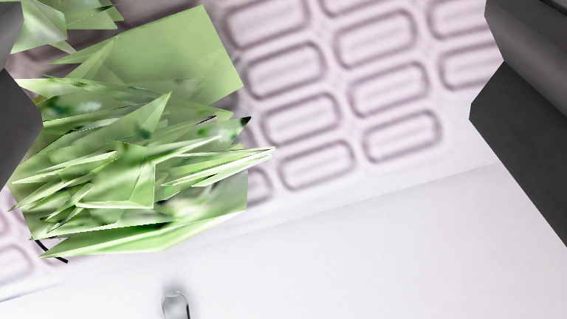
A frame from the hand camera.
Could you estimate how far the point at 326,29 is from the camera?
Roughly 16.3 centimeters from the viewpoint.
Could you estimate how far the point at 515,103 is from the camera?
Roughly 9.8 centimeters from the viewpoint.
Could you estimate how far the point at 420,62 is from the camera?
Roughly 16.8 centimeters from the viewpoint.
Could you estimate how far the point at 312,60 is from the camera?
Roughly 16.6 centimeters from the viewpoint.
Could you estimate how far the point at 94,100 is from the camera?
Roughly 15.0 centimeters from the viewpoint.
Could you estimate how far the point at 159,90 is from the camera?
Roughly 15.0 centimeters from the viewpoint.
